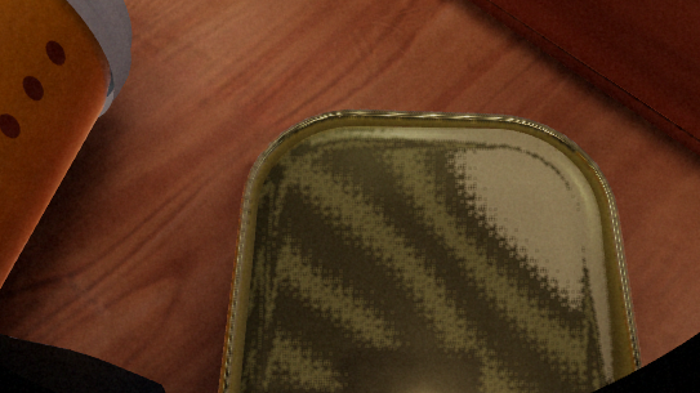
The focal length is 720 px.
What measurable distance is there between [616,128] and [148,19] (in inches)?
4.71

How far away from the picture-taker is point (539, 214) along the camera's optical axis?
10.6 centimetres

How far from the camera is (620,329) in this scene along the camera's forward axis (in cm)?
9.6

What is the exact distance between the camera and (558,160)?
10.9cm

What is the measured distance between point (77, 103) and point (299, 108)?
0.056 metres

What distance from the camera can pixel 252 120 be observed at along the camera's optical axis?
0.172 m

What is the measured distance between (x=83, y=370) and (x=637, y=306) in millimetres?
114

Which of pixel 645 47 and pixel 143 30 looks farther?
pixel 143 30

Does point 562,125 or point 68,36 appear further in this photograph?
point 562,125

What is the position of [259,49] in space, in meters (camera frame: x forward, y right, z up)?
(0.183, -0.023, 0.037)

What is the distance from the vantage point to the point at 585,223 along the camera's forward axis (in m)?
0.105

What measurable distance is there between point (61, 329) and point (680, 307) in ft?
0.419

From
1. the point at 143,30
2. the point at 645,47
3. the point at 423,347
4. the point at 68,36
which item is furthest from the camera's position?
the point at 143,30

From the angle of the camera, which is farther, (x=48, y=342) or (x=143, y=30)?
(x=143, y=30)

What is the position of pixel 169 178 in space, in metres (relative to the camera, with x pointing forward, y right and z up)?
(0.164, -0.041, 0.004)

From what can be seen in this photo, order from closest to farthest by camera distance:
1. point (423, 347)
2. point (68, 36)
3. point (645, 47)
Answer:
point (423, 347) < point (68, 36) < point (645, 47)

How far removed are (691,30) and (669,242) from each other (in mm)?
45

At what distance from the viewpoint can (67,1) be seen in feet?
0.419

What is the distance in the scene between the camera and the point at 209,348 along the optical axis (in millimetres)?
145

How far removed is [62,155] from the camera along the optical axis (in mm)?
134

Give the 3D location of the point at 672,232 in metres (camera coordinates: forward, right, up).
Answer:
(0.159, 0.070, -0.008)

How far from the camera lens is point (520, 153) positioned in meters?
0.110

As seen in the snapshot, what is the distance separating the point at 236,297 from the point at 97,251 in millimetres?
71
